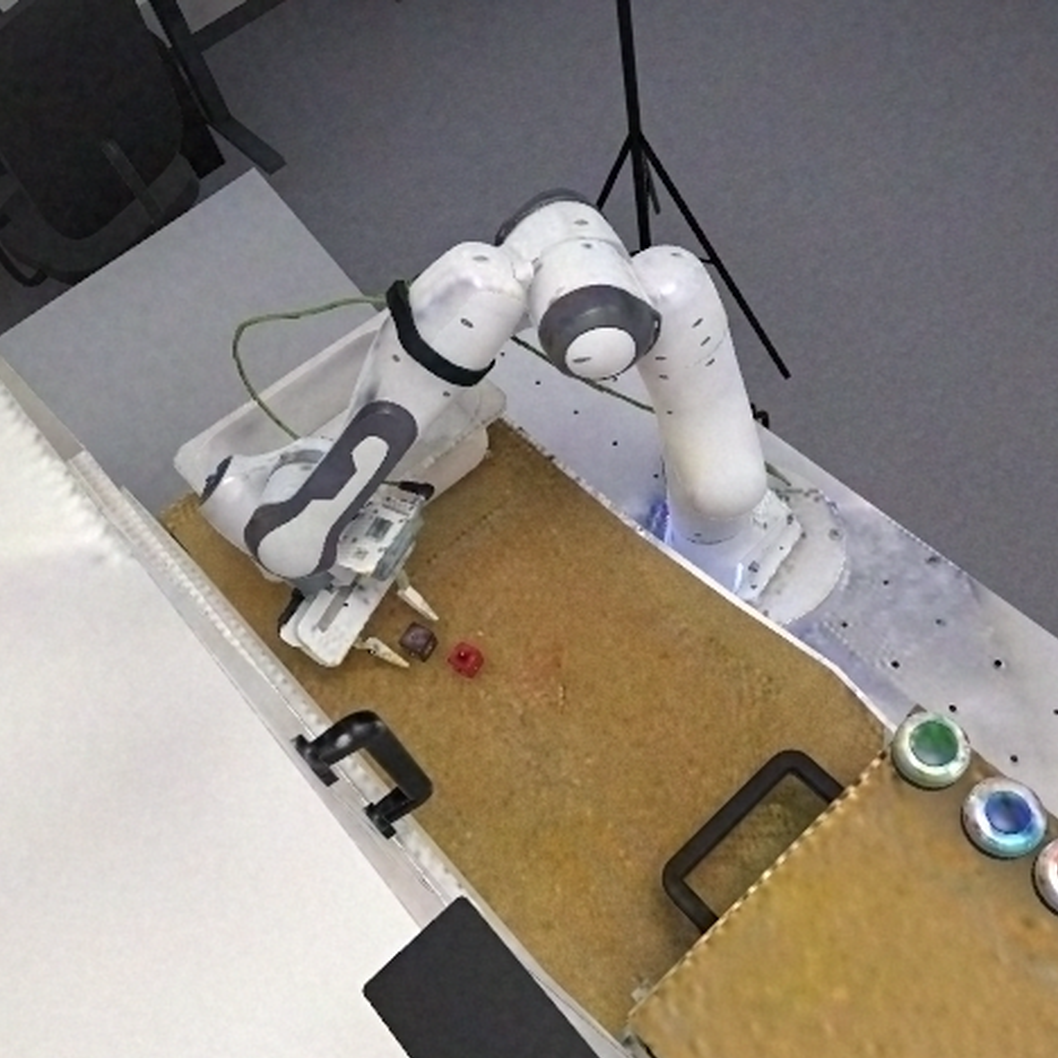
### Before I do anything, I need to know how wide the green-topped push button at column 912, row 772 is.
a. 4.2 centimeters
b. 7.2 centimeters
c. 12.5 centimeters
b

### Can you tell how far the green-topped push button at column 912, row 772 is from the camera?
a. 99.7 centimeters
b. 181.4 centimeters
a

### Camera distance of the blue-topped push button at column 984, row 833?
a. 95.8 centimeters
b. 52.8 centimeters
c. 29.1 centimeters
a

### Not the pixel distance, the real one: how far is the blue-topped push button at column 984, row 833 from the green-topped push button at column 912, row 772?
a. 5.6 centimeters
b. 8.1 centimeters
b

